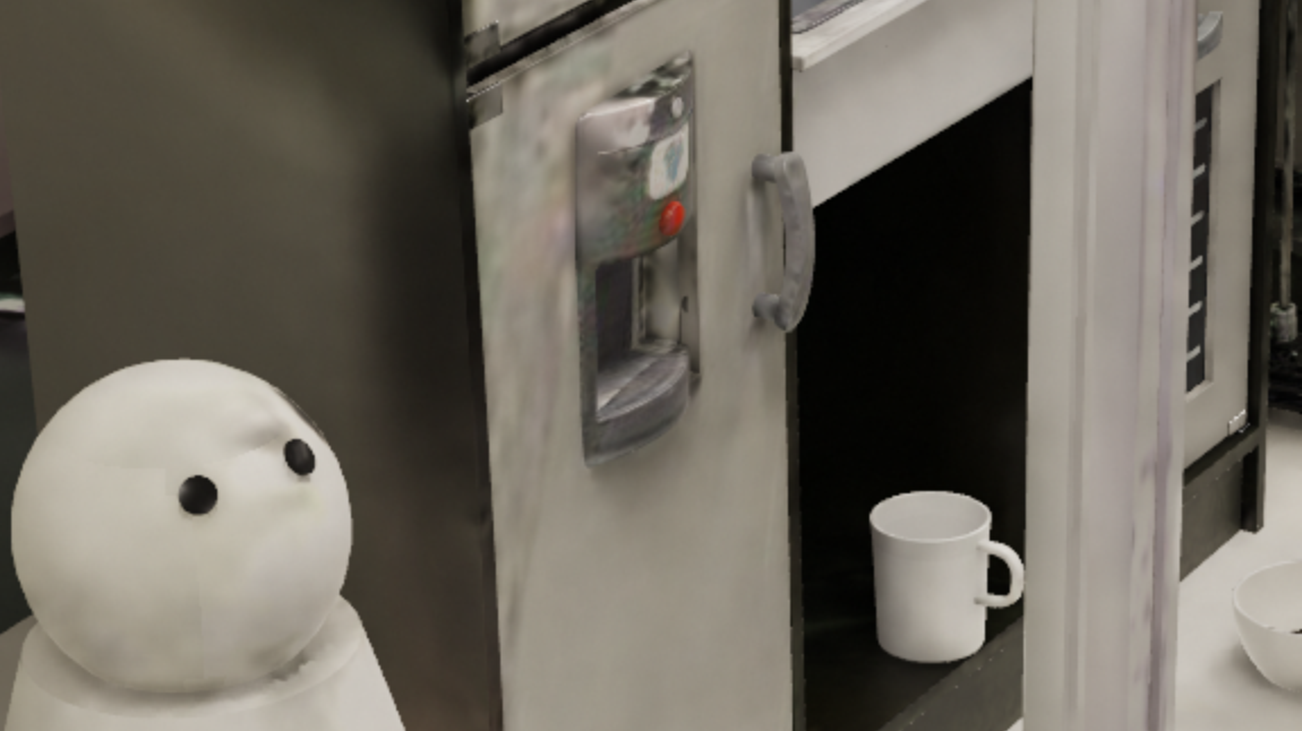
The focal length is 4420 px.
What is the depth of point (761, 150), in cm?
231.6
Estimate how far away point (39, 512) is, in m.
2.020
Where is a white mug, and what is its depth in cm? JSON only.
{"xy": [940, 594], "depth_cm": 263.4}
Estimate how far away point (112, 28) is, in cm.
217.2
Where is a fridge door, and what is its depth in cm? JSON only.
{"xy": [617, 134], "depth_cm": 216.4}
